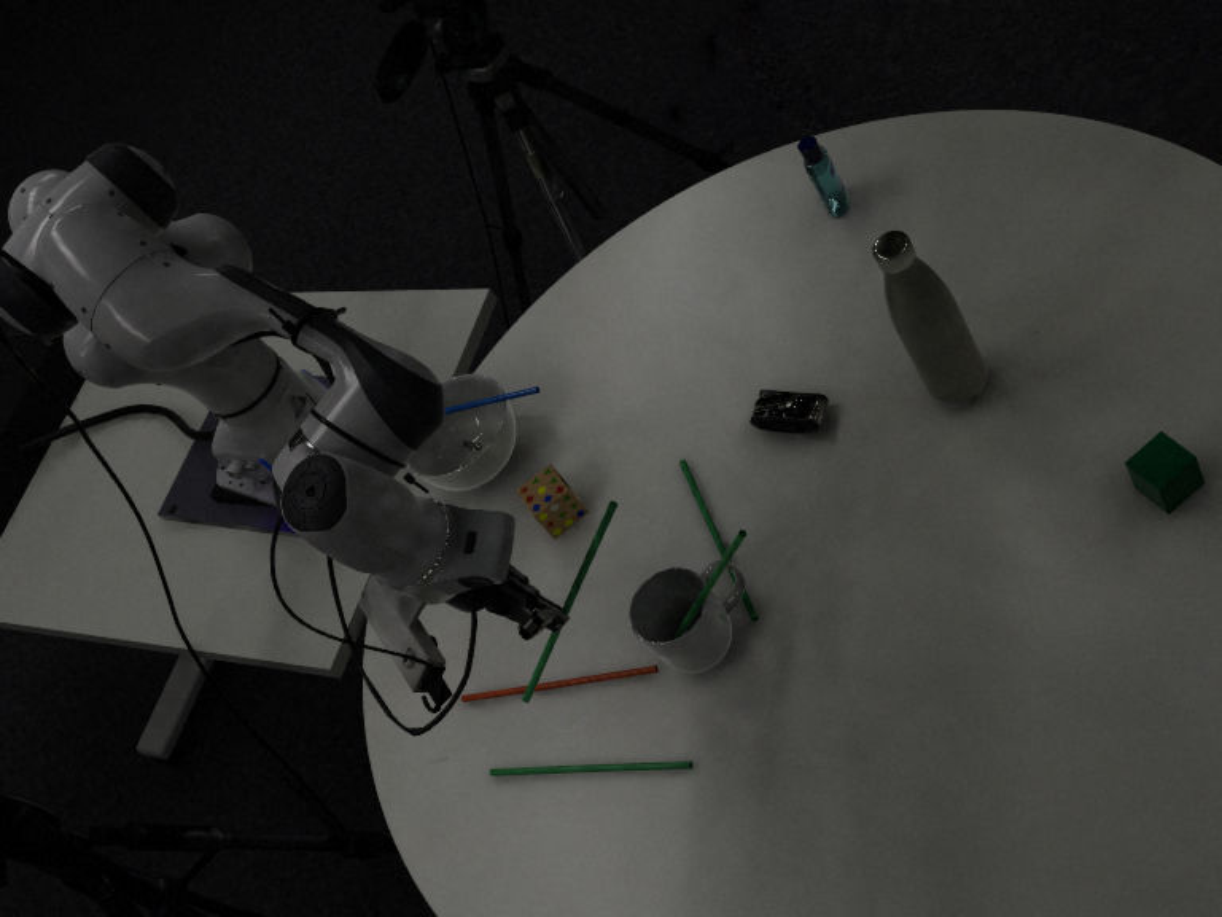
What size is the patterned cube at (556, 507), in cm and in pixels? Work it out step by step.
Actual size ≈ 7.3 cm
Edge pixels: (532, 477), (571, 525)
Apparent size = √((571 - 532)² + (525 - 477)²) = 62 px
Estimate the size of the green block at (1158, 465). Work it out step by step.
Actual size ≈ 6.7 cm
Edge pixels: (1143, 447), (1187, 498)
Apparent size = √((1187 - 1143)² + (498 - 447)²) = 67 px
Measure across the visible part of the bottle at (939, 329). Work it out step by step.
Actual size ≈ 6.9 cm
Edge pixels: (904, 347), (964, 317)
Apparent size = √((964 - 904)² + (347 - 317)²) = 67 px
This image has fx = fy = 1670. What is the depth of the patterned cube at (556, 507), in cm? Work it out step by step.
Depth = focal length × actual size / apparent size = 1670 × 7.3 / 62 = 196.6 cm
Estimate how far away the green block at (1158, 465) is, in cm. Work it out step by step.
Depth = focal length × actual size / apparent size = 1670 × 6.7 / 67 = 167.0 cm
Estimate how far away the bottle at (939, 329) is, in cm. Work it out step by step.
Depth = focal length × actual size / apparent size = 1670 × 6.9 / 67 = 172.0 cm
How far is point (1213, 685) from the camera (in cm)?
154.5
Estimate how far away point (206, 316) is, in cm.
153.0
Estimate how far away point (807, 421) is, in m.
1.896
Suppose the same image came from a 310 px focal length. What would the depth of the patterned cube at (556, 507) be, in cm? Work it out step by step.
Depth = focal length × actual size / apparent size = 310 × 7.3 / 62 = 36.5 cm
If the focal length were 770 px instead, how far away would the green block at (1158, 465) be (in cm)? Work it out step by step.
Depth = focal length × actual size / apparent size = 770 × 6.7 / 67 = 77.0 cm
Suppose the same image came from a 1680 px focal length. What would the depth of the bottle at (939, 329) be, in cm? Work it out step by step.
Depth = focal length × actual size / apparent size = 1680 × 6.9 / 67 = 173.0 cm
